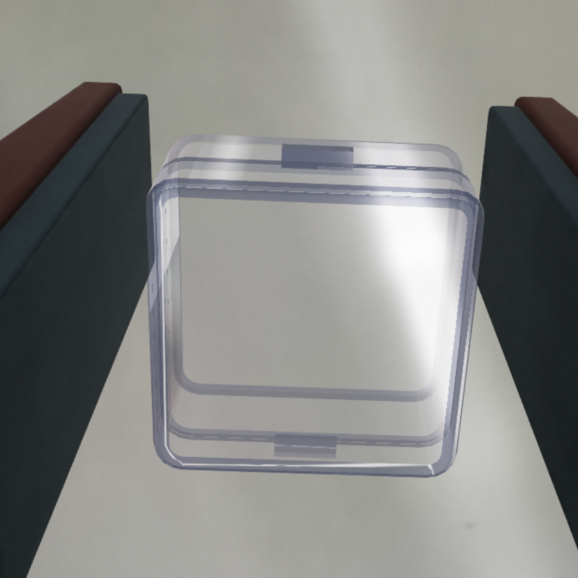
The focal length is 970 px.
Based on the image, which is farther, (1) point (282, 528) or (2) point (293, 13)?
(1) point (282, 528)

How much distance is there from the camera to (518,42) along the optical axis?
22.5cm

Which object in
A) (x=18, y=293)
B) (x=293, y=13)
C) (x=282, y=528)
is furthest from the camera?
(x=282, y=528)

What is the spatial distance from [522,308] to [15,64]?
0.579ft

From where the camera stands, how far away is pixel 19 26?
8.95 inches

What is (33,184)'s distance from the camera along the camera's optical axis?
0.074 m

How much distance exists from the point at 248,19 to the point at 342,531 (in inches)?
5.71

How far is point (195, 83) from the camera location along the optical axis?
23.1 cm

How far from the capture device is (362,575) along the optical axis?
0.286m

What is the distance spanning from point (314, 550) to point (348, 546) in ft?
0.033

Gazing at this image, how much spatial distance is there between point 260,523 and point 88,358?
0.210 metres

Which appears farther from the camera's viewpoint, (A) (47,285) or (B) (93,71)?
(B) (93,71)

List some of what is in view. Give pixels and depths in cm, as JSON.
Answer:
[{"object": "clear plastic box", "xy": [363, 316], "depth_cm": 11.0}]

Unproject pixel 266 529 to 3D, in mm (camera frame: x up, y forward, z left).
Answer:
(-69, 280, 7)

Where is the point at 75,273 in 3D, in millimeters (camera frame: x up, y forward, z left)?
(1, 74, 16)

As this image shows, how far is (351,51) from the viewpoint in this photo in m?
0.227

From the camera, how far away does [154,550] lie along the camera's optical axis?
0.932 ft

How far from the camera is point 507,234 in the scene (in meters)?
0.093
